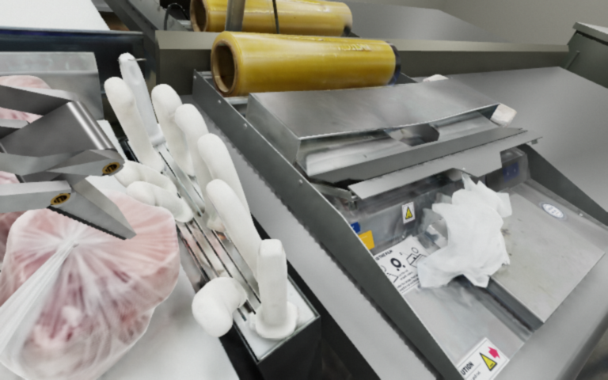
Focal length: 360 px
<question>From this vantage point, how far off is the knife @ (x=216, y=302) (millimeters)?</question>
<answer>247 mm.</answer>
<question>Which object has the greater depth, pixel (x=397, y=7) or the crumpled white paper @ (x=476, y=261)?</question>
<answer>Pixel (x=397, y=7).</answer>
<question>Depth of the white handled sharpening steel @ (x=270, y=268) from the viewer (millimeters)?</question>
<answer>258 mm.</answer>
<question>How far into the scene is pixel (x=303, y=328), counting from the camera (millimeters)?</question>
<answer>338 mm.</answer>
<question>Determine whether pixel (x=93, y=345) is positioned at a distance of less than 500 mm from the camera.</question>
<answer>Yep.</answer>
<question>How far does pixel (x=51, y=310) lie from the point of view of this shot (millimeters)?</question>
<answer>229 mm.</answer>
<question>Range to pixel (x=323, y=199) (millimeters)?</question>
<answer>401 mm.</answer>
